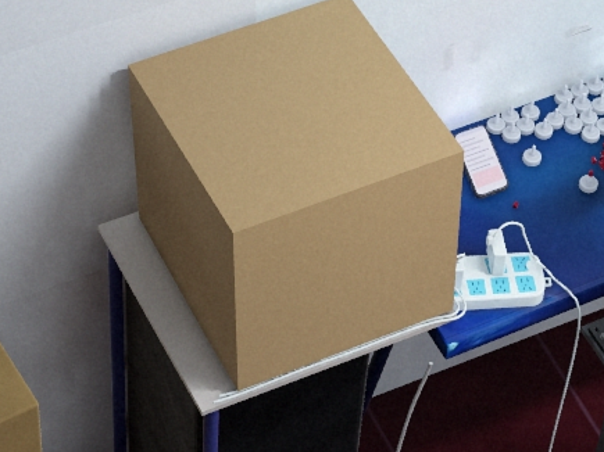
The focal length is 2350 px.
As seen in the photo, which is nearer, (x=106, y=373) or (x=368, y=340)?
(x=368, y=340)

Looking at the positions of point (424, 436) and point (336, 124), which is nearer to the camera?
point (336, 124)

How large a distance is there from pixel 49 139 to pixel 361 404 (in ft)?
2.45

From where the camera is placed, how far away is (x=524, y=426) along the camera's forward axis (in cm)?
469.3

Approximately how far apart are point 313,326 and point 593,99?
0.86m

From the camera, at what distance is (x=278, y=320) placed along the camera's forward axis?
357.3 cm

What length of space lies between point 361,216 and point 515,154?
69.2 centimetres

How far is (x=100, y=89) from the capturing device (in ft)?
12.06

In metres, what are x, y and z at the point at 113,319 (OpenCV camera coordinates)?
(-0.325, 0.161, 4.044)

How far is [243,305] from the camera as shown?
350.9 centimetres

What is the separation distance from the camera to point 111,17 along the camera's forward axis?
3.58 m

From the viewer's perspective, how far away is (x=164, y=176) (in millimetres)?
3644

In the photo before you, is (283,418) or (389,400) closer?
(283,418)

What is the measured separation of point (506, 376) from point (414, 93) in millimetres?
1307

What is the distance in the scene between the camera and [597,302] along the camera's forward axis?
4856 millimetres

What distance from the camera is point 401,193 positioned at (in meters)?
3.50

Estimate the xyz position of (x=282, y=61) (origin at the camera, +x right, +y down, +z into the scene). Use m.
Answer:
(-0.030, -0.254, 3.636)
